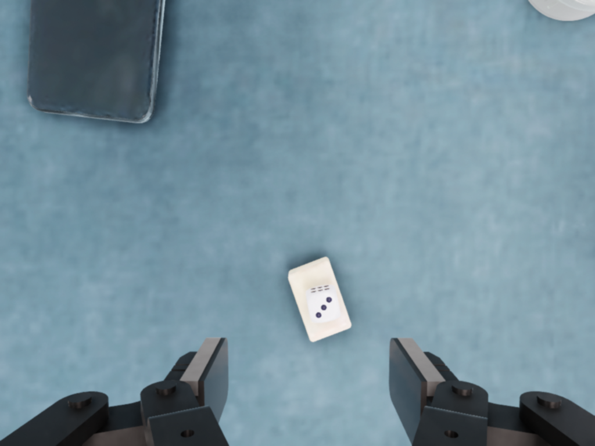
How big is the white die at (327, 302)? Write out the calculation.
Real span: about 1.7 cm
Edges: (308, 306), (338, 300)
Span in pixels = sqrt((338 - 308)^2 + (306 - 300)^2) = 31 px
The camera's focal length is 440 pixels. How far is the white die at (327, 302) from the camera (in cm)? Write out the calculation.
Depth = focal length * real span / span in pixels = 440 * 1.7 / 31 = 24.1 cm
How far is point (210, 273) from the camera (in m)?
0.27
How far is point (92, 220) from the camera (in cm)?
27.0
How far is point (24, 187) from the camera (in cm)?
26.8
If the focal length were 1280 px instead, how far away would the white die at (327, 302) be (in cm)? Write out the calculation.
Depth = focal length * real span / span in pixels = 1280 * 1.7 / 31 = 70.2 cm
